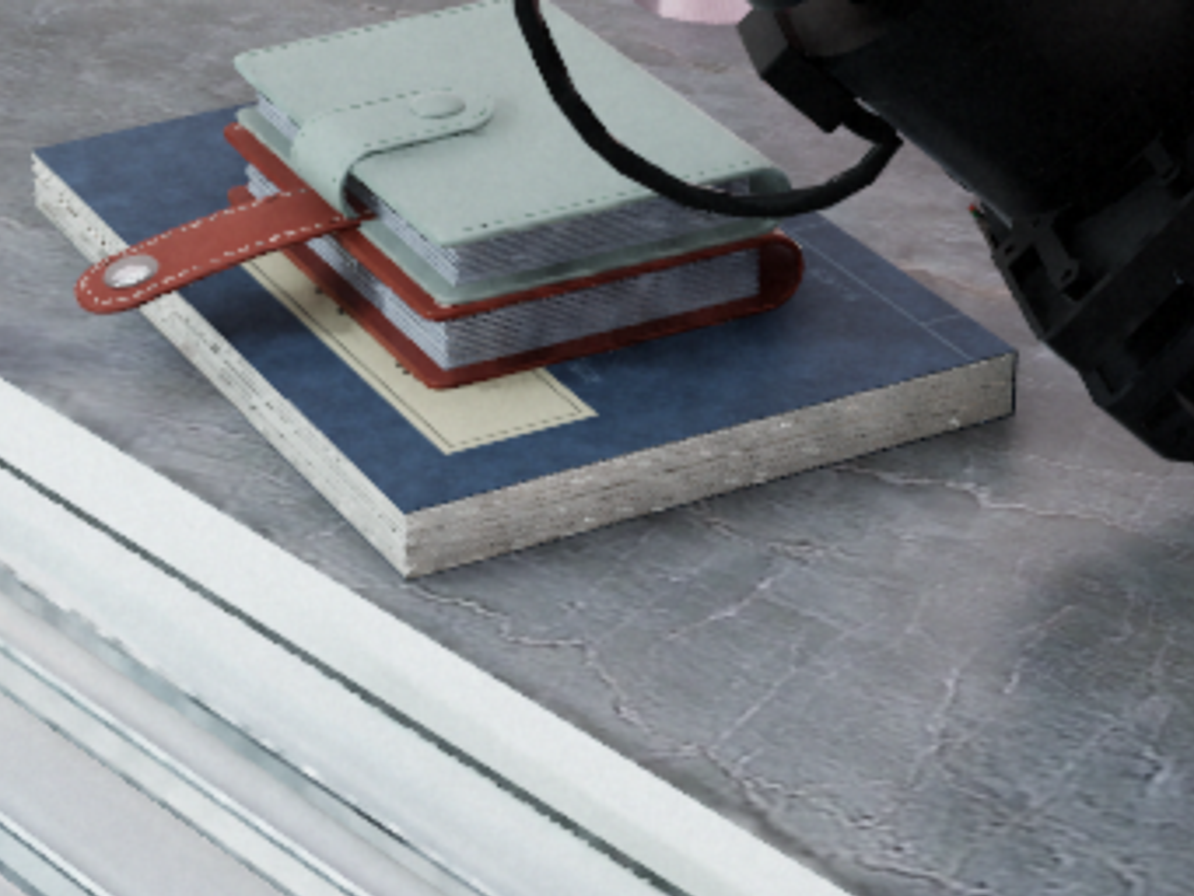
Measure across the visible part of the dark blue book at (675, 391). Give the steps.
Real size ≈ 14.4 cm
Opposite edges: (249, 423), (1014, 367)
Apparent size = sqrt((1014 - 249)^2 + (423 - 367)^2) = 767 px
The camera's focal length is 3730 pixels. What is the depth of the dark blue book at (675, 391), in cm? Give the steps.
Depth = focal length * real size / apparent size = 3730 * 14.4 / 767 = 70.0 cm
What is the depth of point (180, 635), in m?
0.682
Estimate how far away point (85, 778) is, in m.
0.607
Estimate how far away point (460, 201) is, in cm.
69.1
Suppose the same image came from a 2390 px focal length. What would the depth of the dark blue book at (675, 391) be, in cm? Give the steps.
Depth = focal length * real size / apparent size = 2390 * 14.4 / 767 = 44.9 cm
